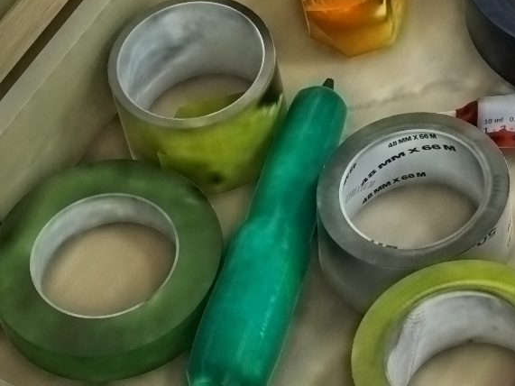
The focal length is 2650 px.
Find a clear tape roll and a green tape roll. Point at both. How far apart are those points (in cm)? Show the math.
Clear tape roll: pixel (436, 153), depth ≈ 138.8 cm
Green tape roll: pixel (165, 208), depth ≈ 137.8 cm
Offset across the image ≈ 14.3 cm
Depth offset = 138.8 - 137.8 = 1.0 cm
Straight-line distance = sqrt(offset across the image^2 + depth offset^2) = sqrt(14.3^2 + 1.0^2) = 14.3 cm
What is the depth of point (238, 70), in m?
1.458
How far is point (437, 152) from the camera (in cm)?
138.7
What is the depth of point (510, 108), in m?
1.403
